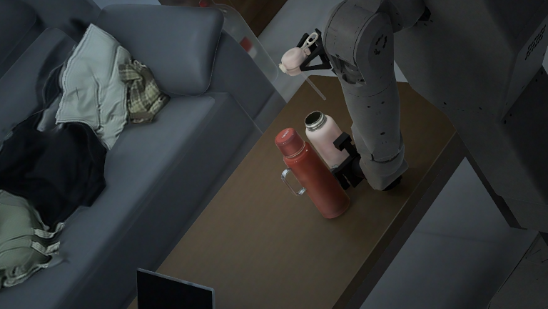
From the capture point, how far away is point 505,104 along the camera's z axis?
2.940m

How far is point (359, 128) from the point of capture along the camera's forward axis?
3023 millimetres

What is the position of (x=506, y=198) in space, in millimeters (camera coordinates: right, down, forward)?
(536, 101, 3256)

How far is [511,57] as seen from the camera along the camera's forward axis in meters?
2.766

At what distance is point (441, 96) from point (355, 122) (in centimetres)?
20.3

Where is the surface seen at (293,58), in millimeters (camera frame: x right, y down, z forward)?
(50, -245, 3604)

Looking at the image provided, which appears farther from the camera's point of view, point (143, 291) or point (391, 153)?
point (143, 291)

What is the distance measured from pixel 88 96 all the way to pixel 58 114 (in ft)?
0.431

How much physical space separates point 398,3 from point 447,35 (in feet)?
0.451

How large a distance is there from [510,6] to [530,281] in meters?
0.935

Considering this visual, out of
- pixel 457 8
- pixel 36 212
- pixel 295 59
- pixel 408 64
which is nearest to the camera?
pixel 457 8

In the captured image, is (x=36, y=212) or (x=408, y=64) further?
(x=36, y=212)

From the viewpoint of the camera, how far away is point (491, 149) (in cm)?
310.1

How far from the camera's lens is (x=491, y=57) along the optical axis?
281.1cm

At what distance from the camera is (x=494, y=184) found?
3217 millimetres

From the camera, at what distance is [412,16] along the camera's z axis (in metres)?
2.811

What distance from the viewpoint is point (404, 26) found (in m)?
2.837
